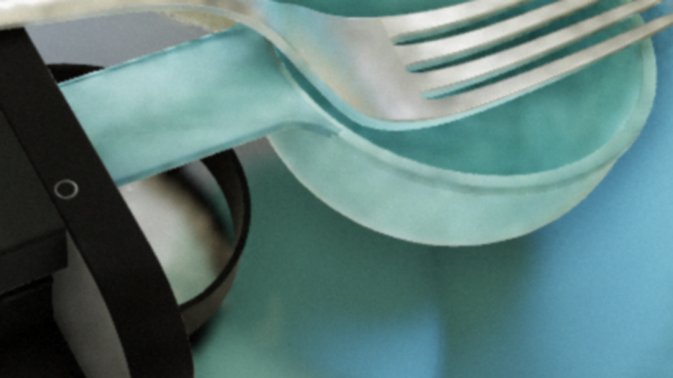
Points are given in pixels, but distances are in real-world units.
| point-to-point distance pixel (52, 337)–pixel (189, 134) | 3.8 cm. |
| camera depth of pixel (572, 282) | 35.9 cm. |
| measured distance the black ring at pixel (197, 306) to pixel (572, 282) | 6.8 cm. |
